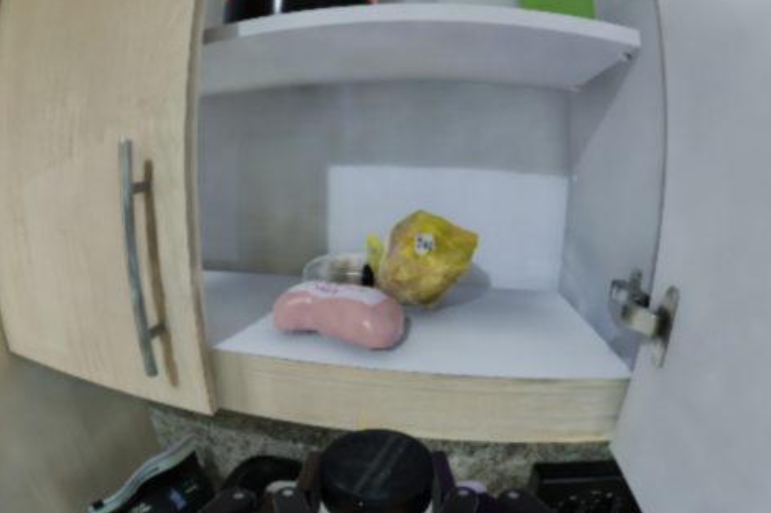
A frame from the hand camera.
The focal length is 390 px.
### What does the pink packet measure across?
approx. 5.3cm

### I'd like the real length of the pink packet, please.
approx. 12.1cm

